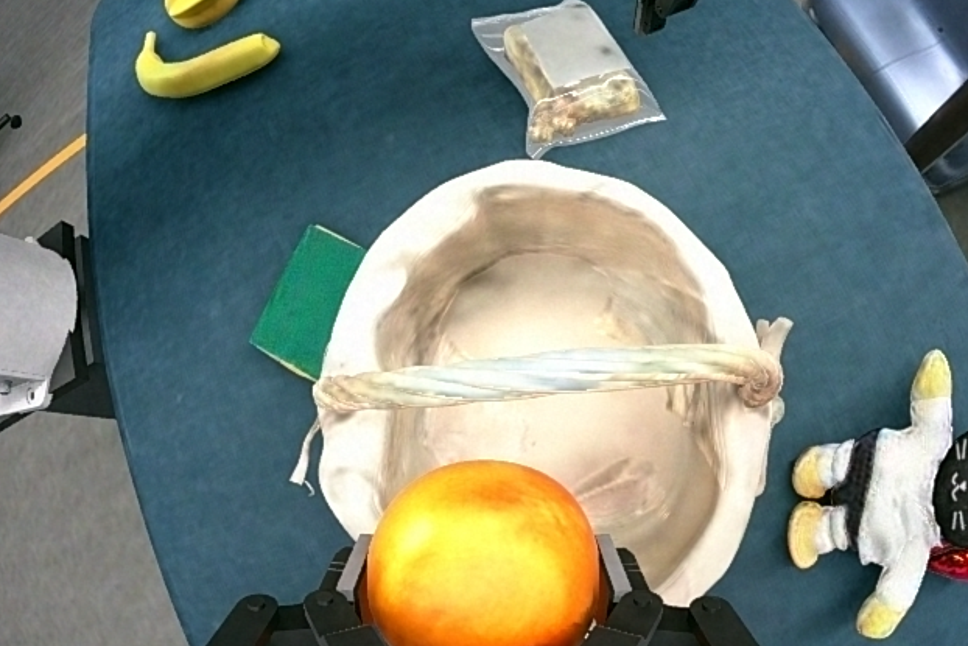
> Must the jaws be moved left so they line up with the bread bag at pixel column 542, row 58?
no
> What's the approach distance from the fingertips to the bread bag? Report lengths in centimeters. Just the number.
22.8
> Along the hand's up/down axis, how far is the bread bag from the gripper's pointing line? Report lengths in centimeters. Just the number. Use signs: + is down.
-24.4
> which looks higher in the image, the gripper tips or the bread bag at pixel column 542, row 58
the bread bag at pixel column 542, row 58
